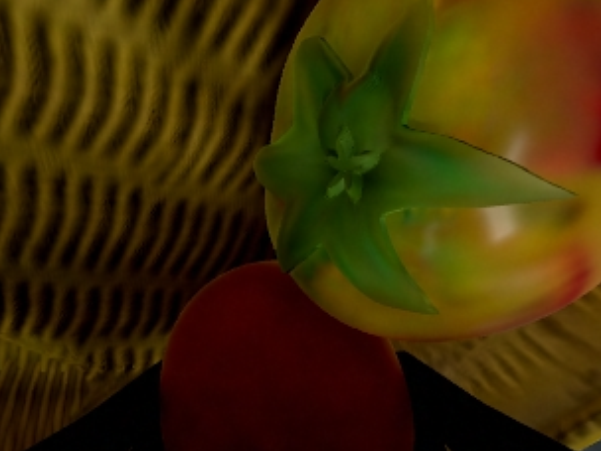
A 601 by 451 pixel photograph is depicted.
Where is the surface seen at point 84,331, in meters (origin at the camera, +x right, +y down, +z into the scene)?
(-0.069, 0.034, 0.116)

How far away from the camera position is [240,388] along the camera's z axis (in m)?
0.072

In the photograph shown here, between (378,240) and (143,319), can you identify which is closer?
(378,240)

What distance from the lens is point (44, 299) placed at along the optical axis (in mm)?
103

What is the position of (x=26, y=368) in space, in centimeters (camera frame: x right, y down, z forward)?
(-8.8, 4.6, 11.5)

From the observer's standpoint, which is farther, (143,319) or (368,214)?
(143,319)

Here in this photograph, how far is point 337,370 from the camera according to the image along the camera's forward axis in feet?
0.245

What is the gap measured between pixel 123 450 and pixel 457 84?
0.286 feet

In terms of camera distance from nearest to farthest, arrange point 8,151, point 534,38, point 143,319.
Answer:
point 534,38, point 8,151, point 143,319

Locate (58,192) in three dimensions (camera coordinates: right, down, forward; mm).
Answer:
(-58, -7, 87)

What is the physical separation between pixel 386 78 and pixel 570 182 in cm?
2.4

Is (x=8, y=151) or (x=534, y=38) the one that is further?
(x=8, y=151)

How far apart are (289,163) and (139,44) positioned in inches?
1.59

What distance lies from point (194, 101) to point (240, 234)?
0.138ft

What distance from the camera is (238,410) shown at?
0.071m

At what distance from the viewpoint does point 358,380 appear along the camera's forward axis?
0.076m

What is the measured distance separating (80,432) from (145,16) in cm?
7.9

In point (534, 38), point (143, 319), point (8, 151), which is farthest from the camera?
point (143, 319)

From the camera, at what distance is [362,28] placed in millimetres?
55

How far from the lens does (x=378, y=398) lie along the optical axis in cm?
7.7

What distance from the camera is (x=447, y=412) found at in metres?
0.076

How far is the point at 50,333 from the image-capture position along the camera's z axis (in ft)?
0.363
